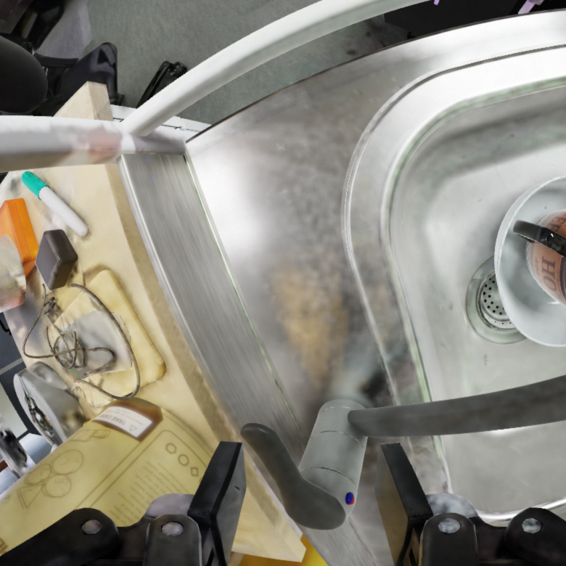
Give me the range from the camera to the faucet at (558, 395).
[A] 172 mm
[B] 92 mm
Answer:
B
Give me the range from the camera to the spot at pixel (289, 284).
[A] 800 mm
[B] 129 mm
[C] 237 mm
[D] 435 mm
Answer:
C
Give me the range from the camera to the dark grey block at (55, 263).
[A] 474 mm
[B] 280 mm
[C] 801 mm
Answer:
B
Give me the range from the camera to the tap lever at (297, 492).
[A] 311 mm
[B] 446 mm
[C] 217 mm
[D] 151 mm
Answer:
D
Give me the range from the camera to the spot at pixel (400, 293).
[A] 124 mm
[B] 210 mm
Answer:
B
